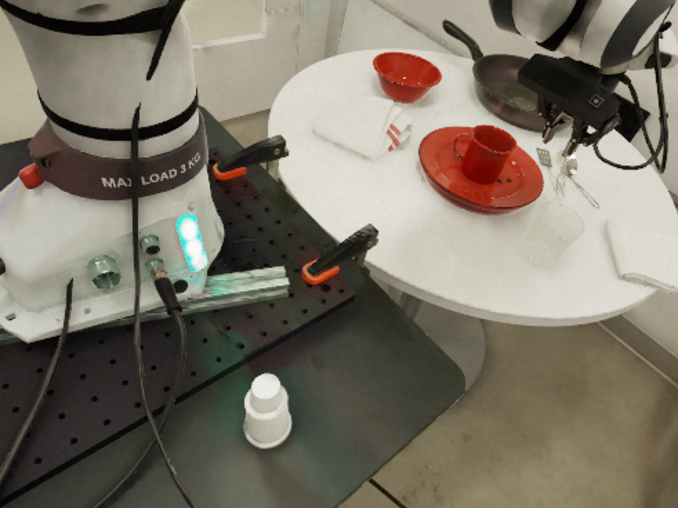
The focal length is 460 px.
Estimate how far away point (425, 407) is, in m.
0.460
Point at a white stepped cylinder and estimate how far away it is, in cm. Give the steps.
Pixel: (272, 412)
Endpoints: (246, 411), (288, 411)
Apparent size = 288 − 246 = 42 px
Physical size ≈ 3.5 cm
Depth = focal length × physical size / apparent size = 460 × 3.5 / 42 = 38.3 cm
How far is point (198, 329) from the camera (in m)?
0.455
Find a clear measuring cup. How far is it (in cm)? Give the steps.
Pixel: (557, 217)
Endpoints: (523, 255), (568, 207)
Apparent size = √((568 − 523)² + (255 − 207)²) = 66 px
Physical size ≈ 11.1 cm
Depth = focal length × physical size / apparent size = 460 × 11.1 / 66 = 77.4 cm
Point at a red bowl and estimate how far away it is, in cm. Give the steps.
Pixel: (410, 87)
Endpoints: (376, 77), (441, 77)
Apparent size = 441 − 376 = 65 px
Physical size ≈ 15.4 cm
Depth = focal length × physical size / apparent size = 460 × 15.4 / 65 = 109.0 cm
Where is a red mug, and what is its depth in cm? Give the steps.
Pixel: (486, 140)
Endpoints: (465, 176), (496, 127)
Apparent size = √((496 − 465)² + (176 − 127)²) = 58 px
Physical size ≈ 11.3 cm
Depth = focal length × physical size / apparent size = 460 × 11.3 / 58 = 89.6 cm
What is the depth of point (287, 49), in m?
2.114
